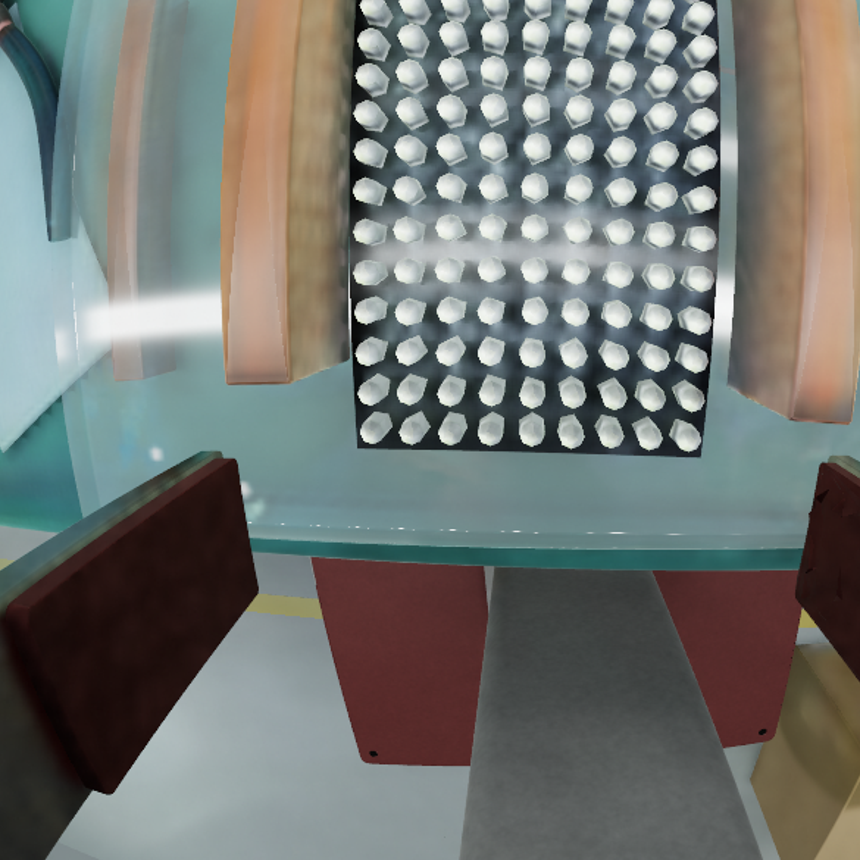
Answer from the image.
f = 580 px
Q: Relative to the claw's center line in the wrist camera, how far up or down is the rectangular panel located at (581,334)? Measure in metres. A rough figure will do.
A: Approximately 0.02 m up.
Q: Gripper-to-spot at (307,27) alignment offset, please. Measure in metres. A rough figure will do.
A: 0.03 m to the left and 0.08 m up should do it.
Q: Determine whether the spot at (343,150) is within 0.04 m of the end-effector fingertips.
A: no
Q: Hey, is the hand aimed at the spot at (397,0) to within about 0.039 m?
A: no
Q: Determine if the end effector, advanced 0.07 m along its pointing direction, would still be short of the rectangular panel located at (581,334).
A: no
